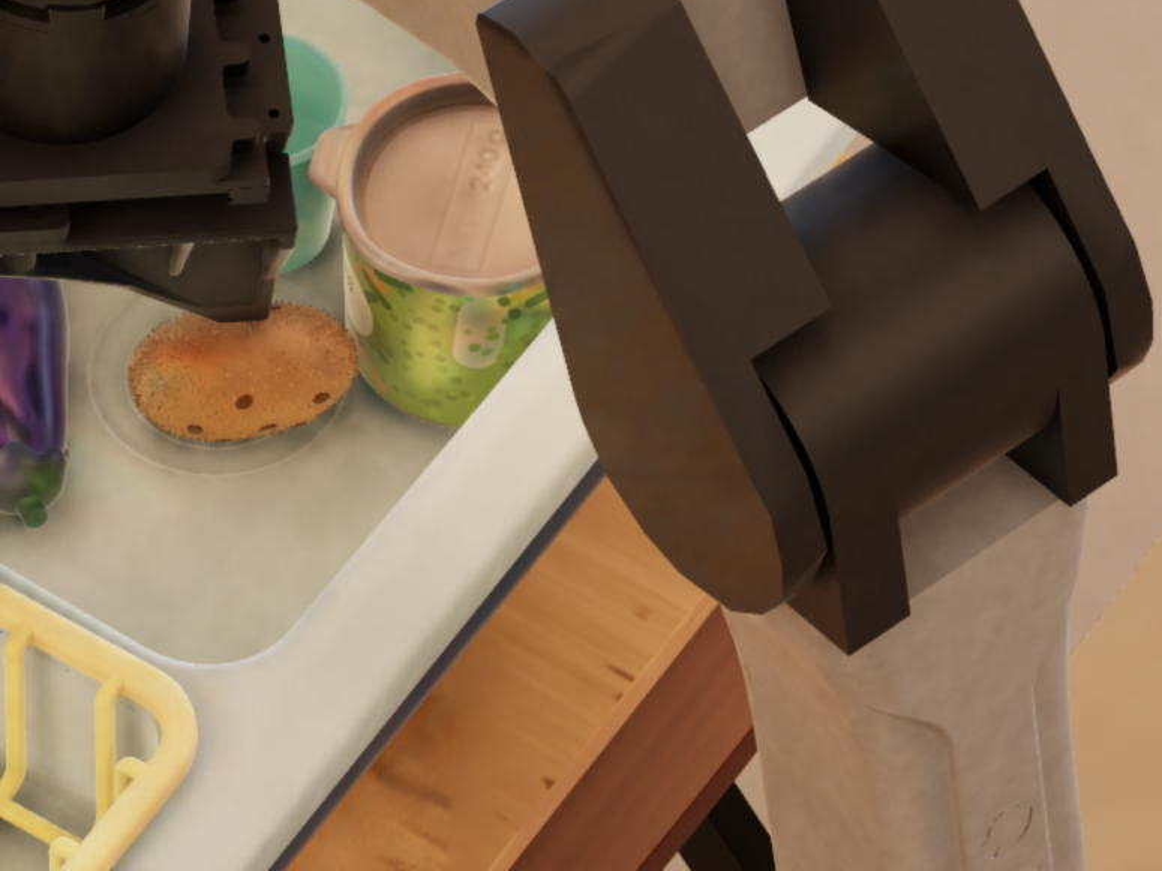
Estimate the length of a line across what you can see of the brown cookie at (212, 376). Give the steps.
True span ≈ 5.5 cm
Edges: (130, 387), (356, 359)
Span in pixels = √((356 - 130)² + (387 - 359)²) = 228 px
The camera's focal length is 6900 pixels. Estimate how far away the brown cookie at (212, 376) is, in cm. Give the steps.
Depth = focal length · true span / span in pixels = 6900 · 5.5 / 228 = 166.4 cm
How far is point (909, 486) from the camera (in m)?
1.259
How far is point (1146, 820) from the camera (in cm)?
166.7
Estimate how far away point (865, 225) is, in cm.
125.9
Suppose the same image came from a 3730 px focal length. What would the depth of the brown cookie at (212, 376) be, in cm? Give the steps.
Depth = focal length · true span / span in pixels = 3730 · 5.5 / 228 = 90.0 cm
